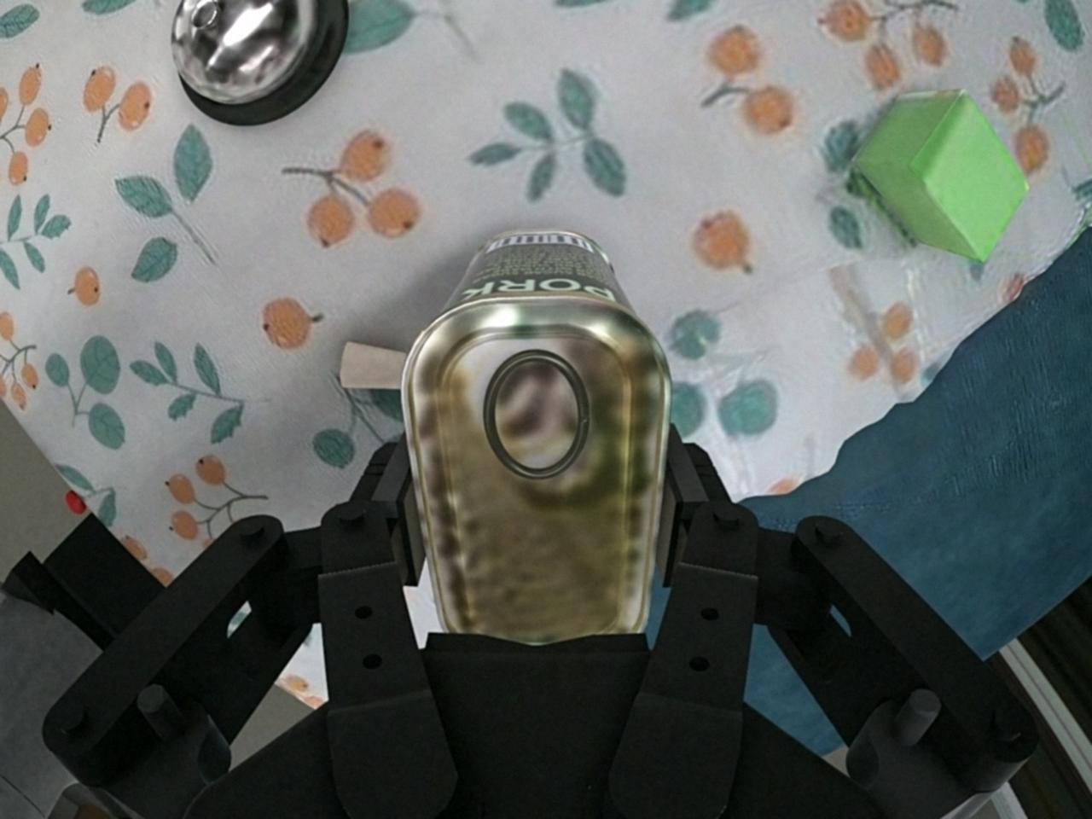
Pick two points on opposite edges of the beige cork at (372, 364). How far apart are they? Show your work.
Physical size ≈ 1.8 cm
Edges: (368, 388), (376, 347)
Apparent size = √((376 − 368)² + (388 − 347)²) = 42 px
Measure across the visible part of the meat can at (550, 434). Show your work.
Physical size ≈ 5.1 cm
Edges: (408, 451), (670, 420)
Apparent size = √((670 − 408)² + (451 − 420)²) = 264 px
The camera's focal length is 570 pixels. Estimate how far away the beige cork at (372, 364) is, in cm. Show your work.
Distance = focal length × physical size ÷ apparent size = 570 × 1.8 ÷ 42 = 24.4 cm
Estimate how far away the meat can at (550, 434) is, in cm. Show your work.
Distance = focal length × physical size ÷ apparent size = 570 × 5.1 ÷ 264 = 11.0 cm
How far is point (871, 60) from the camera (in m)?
0.190
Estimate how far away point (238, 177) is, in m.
0.211
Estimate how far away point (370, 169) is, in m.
0.214
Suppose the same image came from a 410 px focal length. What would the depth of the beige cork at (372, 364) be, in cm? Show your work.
Distance = focal length × physical size ÷ apparent size = 410 × 1.8 ÷ 42 = 17.6 cm
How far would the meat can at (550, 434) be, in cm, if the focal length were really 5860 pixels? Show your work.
Distance = focal length × physical size ÷ apparent size = 5860 × 5.1 ÷ 264 = 113.2 cm
